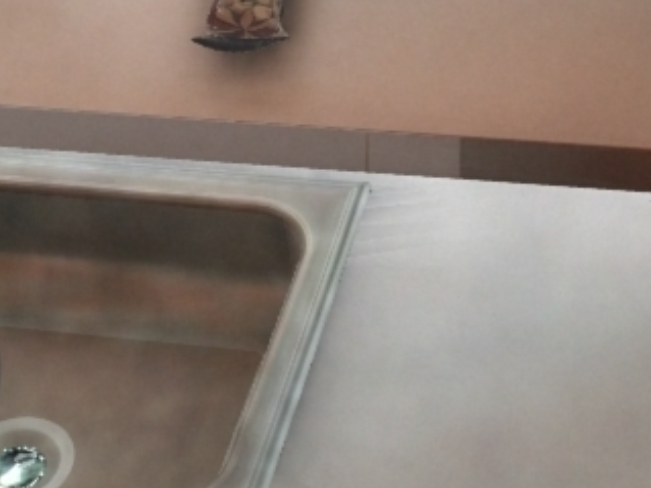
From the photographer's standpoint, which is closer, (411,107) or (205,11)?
(411,107)

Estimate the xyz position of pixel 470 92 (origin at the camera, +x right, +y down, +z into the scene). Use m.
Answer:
(0.064, -0.067, 0.981)

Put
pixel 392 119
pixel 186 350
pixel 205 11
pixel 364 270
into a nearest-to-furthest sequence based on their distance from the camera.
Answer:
pixel 392 119
pixel 205 11
pixel 364 270
pixel 186 350

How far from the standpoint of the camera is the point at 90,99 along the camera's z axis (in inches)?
39.87

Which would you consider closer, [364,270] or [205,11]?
[205,11]

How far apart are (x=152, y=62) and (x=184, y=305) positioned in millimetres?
763

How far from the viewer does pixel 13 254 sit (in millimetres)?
1805

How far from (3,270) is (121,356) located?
13.3 cm

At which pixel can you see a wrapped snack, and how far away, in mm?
(235, 25), 1007 mm

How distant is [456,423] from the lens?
4.970 feet

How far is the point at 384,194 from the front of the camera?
5.550 feet

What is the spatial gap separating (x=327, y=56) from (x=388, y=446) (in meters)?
0.546

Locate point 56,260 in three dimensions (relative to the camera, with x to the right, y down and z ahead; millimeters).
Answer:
(-217, 13, 1797)

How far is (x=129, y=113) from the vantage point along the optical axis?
39.46 inches

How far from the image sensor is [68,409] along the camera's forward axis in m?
1.726

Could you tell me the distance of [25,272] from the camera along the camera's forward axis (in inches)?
71.22

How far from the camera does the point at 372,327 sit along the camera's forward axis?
5.218 ft

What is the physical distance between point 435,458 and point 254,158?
536mm
